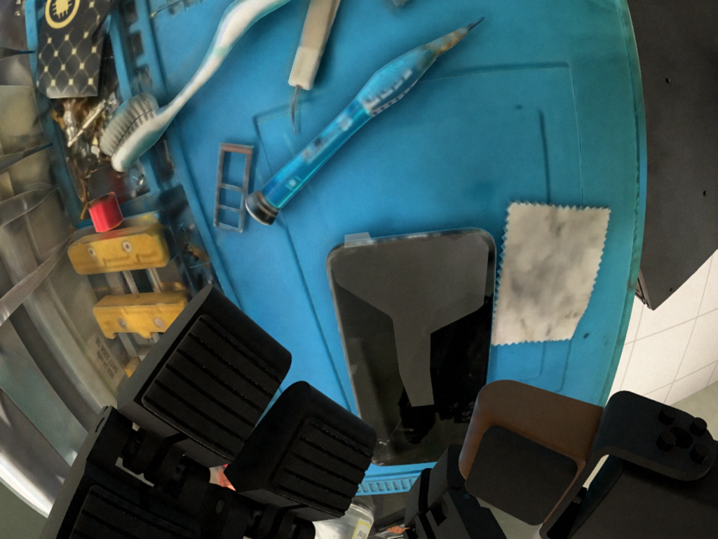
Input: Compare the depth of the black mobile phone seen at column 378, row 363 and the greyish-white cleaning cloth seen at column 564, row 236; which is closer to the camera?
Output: the greyish-white cleaning cloth
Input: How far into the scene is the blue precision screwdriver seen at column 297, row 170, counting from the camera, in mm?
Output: 123 mm
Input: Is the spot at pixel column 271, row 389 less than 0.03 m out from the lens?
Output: no
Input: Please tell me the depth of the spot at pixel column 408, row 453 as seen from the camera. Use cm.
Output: 20.1 cm
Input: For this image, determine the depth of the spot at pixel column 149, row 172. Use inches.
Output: 5.2 in
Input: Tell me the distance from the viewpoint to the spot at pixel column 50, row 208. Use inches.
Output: 5.1 in
